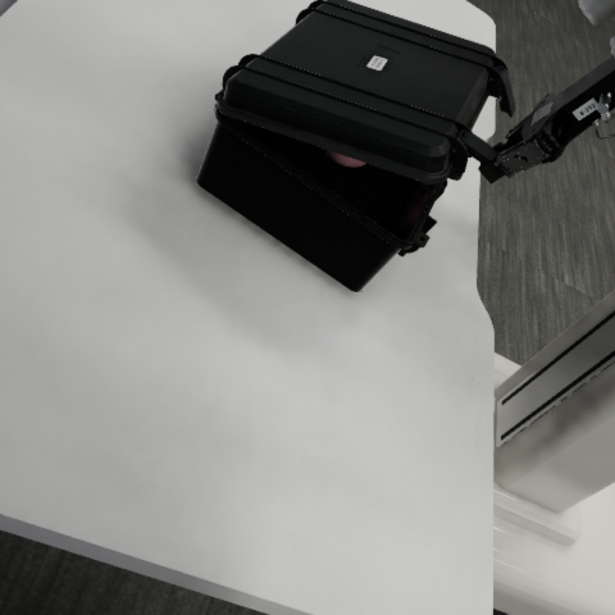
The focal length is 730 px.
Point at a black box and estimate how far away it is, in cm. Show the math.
Position in the image: (345, 223)
Edge pixels: (252, 53), (446, 187)
Span in pixels = sqrt((446 - 252)**2 + (187 - 53)**2) = 236 px
Physical span ~ 22.4 cm
Depth = focal length * physical span / span in pixels = 730 * 22.4 / 236 = 69.3 cm
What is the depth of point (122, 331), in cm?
59.5
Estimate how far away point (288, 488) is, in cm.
59.1
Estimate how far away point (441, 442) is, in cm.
70.6
